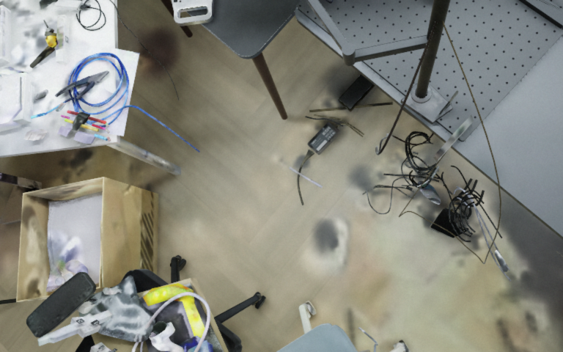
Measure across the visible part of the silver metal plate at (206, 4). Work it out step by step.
Physical span: about 13.1 cm
Edge pixels: (173, 13), (213, 13)
Apparent span = 213 - 173 = 40 px
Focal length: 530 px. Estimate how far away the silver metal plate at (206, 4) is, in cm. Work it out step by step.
Depth = focal length * physical span / apparent span = 530 * 13.1 / 40 = 173.6 cm
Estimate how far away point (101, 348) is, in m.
1.71
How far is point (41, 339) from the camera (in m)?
1.64
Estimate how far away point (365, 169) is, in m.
2.31
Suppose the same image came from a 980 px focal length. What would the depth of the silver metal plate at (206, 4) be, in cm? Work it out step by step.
Depth = focal length * physical span / apparent span = 980 * 13.1 / 40 = 320.9 cm
